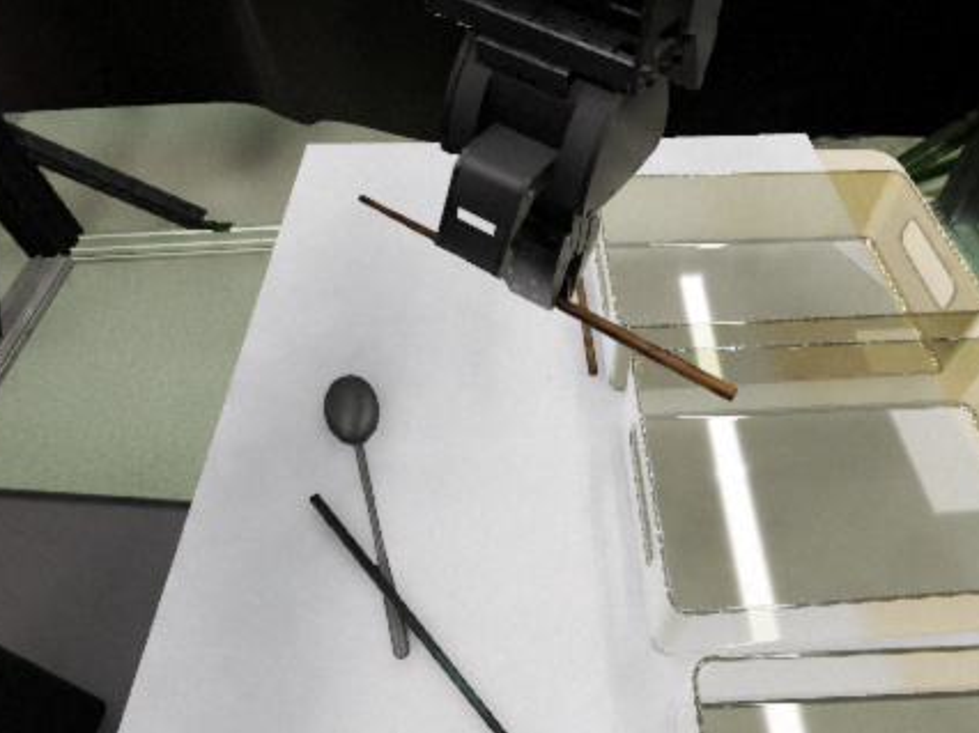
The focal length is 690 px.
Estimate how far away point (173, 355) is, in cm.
128.6
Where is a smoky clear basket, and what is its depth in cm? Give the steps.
Location: (800, 543)
Edge pixels: (882, 340), (906, 638)
Apparent span = sqrt((906 - 882)^2 + (638 - 340)^2) = 299 px
True span: about 17.0 cm
Distance from the camera = focal length * true span / apparent span = 690 * 17.0 / 299 = 39.2 cm
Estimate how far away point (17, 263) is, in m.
1.44
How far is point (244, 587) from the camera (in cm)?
39.0
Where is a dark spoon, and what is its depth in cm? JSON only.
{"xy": [350, 407], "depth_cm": 46.9}
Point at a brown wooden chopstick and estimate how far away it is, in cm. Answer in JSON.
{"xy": [672, 361], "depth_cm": 35.5}
